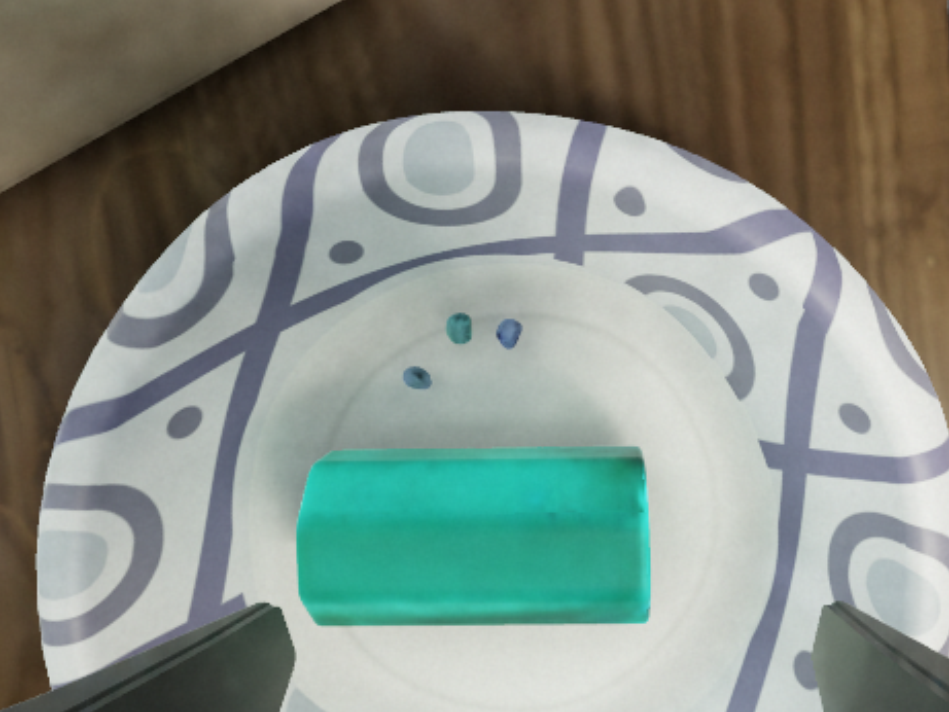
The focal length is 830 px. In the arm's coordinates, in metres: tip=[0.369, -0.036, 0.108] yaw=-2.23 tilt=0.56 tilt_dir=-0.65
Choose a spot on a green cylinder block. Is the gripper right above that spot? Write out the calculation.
Green cylinder block: at (530, 540)
Spot straight below the gripper: (563, 543)
Error right in the image ~ -0.006 m
Error up in the image ~ 0.001 m
Image right, in the arm's axes = (cos(yaw), sin(yaw)) = (cos(-2.23), sin(-2.23)) = (-0.612, -0.790)
Image up, in the arm's axes = (-sin(yaw), cos(yaw)) = (0.790, -0.612)
Move = error right * image right + error up * image up = -0.006 * (-0.612, -0.790) + 0.001 * (0.790, -0.612) = (0.004, 0.004) m
Target = tip + move = (0.369, -0.036) + (0.004, 0.004) = (0.373, -0.032) m
Distance to move = sqrt(0.004**2 + 0.004**2) = 0.006 m
Lined up (within 0.02 m)? 0.006 < 0.02, so yes
